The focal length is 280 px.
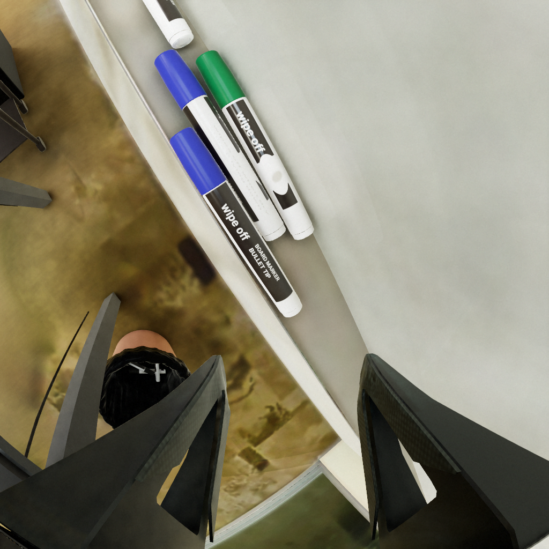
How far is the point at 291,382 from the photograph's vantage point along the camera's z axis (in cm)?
125.1

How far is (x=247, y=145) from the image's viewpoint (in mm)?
160

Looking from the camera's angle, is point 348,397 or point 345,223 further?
point 348,397

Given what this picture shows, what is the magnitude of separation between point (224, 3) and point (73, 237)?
91.0cm

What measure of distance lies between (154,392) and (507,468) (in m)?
1.066

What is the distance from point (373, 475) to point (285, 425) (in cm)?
141.2

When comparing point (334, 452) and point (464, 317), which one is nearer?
point (464, 317)

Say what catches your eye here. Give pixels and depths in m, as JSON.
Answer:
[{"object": "blue marker", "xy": [238, 226], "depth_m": 0.163}, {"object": "green marker", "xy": [277, 190], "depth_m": 0.172}]

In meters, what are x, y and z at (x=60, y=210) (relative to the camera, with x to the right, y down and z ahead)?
(-0.696, -0.207, 0.723)

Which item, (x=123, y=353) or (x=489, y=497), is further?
(x=123, y=353)

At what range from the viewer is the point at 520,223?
0.070m

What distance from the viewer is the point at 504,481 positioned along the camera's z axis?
0.084ft

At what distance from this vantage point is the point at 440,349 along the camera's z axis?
155 millimetres

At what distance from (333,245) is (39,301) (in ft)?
3.299

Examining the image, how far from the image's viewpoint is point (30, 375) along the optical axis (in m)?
0.733

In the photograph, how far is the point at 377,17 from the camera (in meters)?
0.063

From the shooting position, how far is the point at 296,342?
218 mm

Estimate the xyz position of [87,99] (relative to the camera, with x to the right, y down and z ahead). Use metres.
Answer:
(-0.630, -0.590, 0.678)
